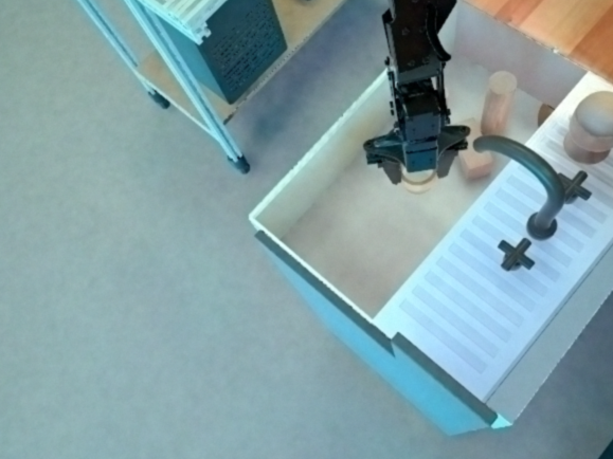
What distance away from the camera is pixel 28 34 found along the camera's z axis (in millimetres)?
1487

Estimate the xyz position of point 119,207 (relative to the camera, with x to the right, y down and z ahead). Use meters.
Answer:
(-0.402, -0.047, 1.268)

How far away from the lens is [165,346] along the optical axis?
1.144 metres

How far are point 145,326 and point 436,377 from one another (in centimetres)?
85.0

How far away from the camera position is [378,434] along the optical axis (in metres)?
1.022

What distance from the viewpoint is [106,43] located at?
4.690 feet

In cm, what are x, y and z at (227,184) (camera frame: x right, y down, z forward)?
(-16.7, -9.5, 123.9)

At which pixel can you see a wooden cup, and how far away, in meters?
(597, 151), 0.531 meters

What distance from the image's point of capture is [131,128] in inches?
52.42

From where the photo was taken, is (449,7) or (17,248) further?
(17,248)

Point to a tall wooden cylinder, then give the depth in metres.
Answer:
(498, 88), 0.607 metres

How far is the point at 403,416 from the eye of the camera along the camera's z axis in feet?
3.362

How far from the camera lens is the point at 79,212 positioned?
4.205 ft

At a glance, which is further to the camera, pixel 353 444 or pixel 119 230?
pixel 119 230

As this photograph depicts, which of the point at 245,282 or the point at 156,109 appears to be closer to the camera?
the point at 245,282

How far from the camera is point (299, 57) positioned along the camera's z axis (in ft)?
4.315

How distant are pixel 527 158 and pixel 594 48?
0.230m

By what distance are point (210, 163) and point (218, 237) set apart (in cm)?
17.2

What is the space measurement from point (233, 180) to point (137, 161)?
23.2 centimetres
